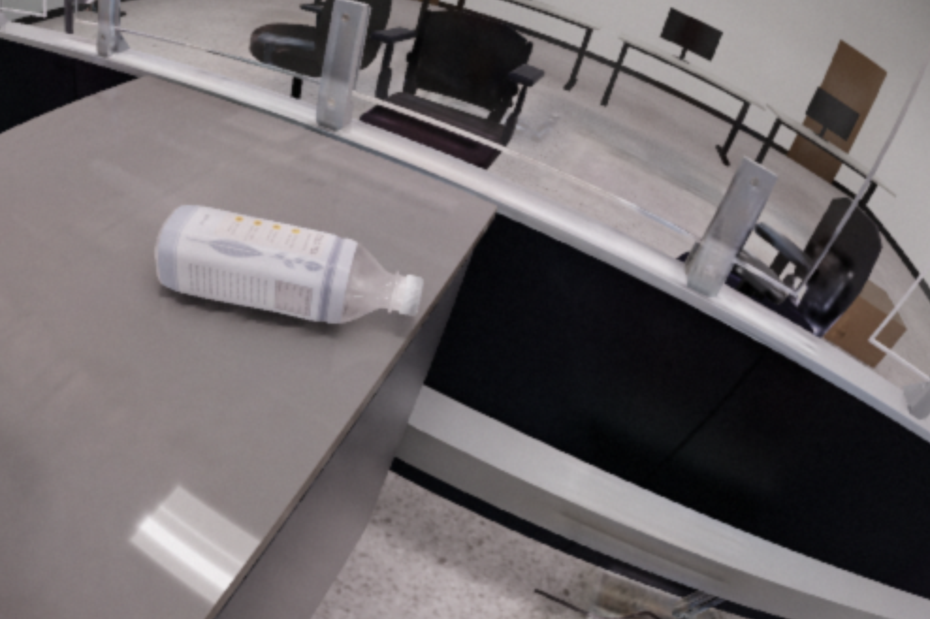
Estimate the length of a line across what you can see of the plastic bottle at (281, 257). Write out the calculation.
True span: about 6.5 cm
Endpoints: (271, 310), (289, 224)
Apparent span = sqrt((289 - 271)^2 + (310 - 224)^2) = 88 px
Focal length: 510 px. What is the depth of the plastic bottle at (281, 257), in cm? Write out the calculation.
Distance from the camera = focal length * true span / apparent span = 510 * 6.5 / 88 = 37.7 cm
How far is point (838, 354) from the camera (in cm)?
51.5
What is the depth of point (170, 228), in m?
0.342
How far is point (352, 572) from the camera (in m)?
0.993
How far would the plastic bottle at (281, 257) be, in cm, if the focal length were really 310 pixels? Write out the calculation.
Distance from the camera = focal length * true span / apparent span = 310 * 6.5 / 88 = 22.9 cm
